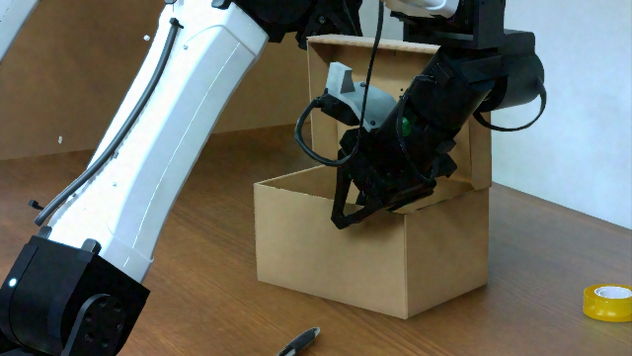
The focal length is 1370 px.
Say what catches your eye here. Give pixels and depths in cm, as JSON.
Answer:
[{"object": "black pen", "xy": [296, 345], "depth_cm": 117.5}]

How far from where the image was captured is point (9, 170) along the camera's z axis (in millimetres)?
1872

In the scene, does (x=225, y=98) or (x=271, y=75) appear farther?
(x=271, y=75)

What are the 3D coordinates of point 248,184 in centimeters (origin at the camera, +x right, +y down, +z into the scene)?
(-8.7, 0.8, 177.1)

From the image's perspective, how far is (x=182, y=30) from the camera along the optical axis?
36.58 inches

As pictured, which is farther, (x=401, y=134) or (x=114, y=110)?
(x=114, y=110)

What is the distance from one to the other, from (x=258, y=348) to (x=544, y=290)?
1.013 ft

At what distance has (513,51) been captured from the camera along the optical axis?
47.33 inches

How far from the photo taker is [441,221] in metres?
1.28

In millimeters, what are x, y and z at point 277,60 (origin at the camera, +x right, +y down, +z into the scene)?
(-59, -181, 2120)

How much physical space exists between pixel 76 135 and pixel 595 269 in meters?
0.87

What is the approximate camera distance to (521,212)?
5.299 ft

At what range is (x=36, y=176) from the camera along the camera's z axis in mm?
1836

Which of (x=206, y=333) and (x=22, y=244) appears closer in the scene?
(x=206, y=333)

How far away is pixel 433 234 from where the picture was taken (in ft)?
4.17

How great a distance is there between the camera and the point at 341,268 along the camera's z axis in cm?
130.2

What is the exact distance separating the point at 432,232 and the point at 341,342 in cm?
14.1

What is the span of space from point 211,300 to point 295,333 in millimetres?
128
